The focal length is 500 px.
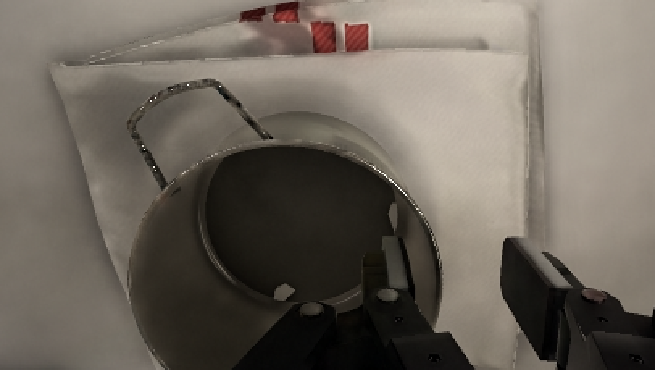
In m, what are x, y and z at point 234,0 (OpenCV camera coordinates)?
(-0.037, -0.073, 0.197)

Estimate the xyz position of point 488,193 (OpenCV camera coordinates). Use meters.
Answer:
(0.066, 0.003, 0.201)

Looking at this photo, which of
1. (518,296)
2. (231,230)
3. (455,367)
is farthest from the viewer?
(231,230)

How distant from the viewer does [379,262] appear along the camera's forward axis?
0.491 feet

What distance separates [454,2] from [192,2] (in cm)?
10.3

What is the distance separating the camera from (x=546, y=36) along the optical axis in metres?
0.198

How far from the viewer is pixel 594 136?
210 mm

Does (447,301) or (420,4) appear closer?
(420,4)

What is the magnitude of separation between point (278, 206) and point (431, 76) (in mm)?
80

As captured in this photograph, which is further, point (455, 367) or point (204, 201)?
point (204, 201)

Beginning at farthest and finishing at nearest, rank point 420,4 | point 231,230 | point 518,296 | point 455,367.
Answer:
point 231,230, point 420,4, point 518,296, point 455,367

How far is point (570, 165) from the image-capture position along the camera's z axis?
0.214m

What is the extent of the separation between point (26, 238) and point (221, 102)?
0.113 metres

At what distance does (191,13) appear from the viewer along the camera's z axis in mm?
199

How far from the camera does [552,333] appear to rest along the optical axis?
13.0 cm

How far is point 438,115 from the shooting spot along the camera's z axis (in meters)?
0.193

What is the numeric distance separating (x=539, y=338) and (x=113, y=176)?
0.535ft

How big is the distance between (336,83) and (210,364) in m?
0.109

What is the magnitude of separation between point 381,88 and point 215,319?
0.355 ft

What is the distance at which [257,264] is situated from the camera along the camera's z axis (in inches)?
8.46

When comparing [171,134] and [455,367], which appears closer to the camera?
[455,367]

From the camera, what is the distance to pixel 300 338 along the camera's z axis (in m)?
0.106

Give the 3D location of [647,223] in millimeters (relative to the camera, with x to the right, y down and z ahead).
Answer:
(147, 18, 221)
